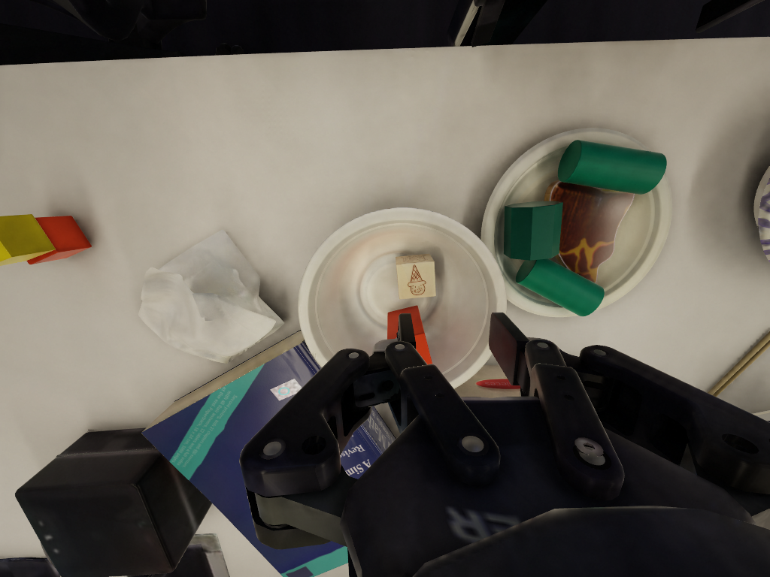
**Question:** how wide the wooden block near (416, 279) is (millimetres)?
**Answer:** 30 mm, roughly.

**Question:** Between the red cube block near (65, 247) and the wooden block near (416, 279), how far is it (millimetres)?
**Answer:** Estimated: 291 mm.

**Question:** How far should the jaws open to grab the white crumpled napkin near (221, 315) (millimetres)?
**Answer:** About 103 mm.

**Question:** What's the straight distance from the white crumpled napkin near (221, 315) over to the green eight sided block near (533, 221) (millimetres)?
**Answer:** roughly 244 mm

